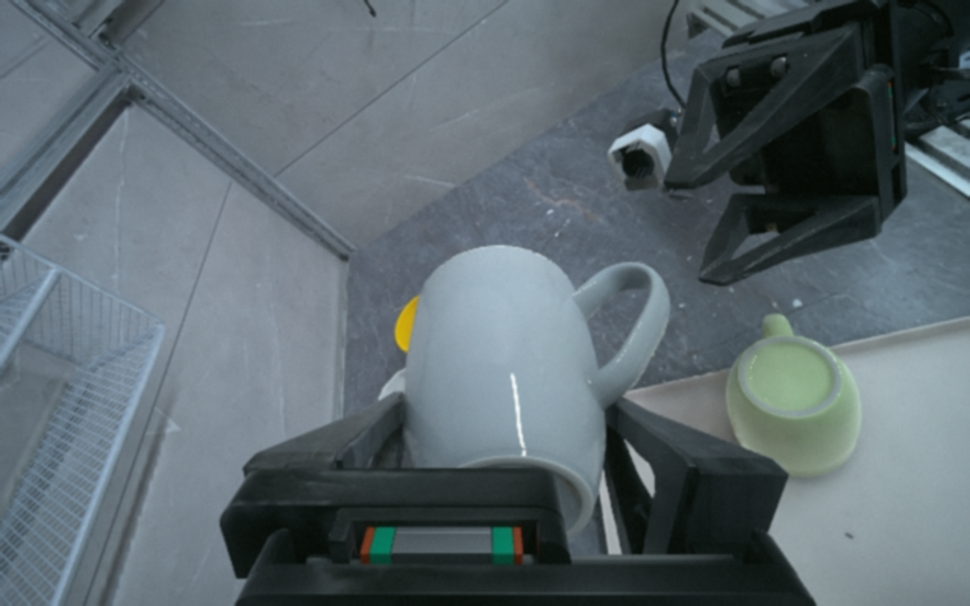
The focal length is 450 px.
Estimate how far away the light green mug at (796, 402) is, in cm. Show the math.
True size ≈ 9.5 cm
Edges: (735, 362), (856, 442)
Apparent size = sqrt((856 - 735)^2 + (442 - 362)^2) = 145 px
Depth = focal length * true size / apparent size = 450 * 9.5 / 145 = 29.5 cm
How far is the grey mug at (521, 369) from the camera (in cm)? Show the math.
True size ≈ 8.1 cm
Edges: (412, 326), (610, 404)
Apparent size = sqrt((610 - 412)^2 + (404 - 326)^2) = 213 px
Depth = focal length * true size / apparent size = 450 * 8.1 / 213 = 17.1 cm
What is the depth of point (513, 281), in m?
0.176
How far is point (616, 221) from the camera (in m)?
0.568
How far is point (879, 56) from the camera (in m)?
0.186
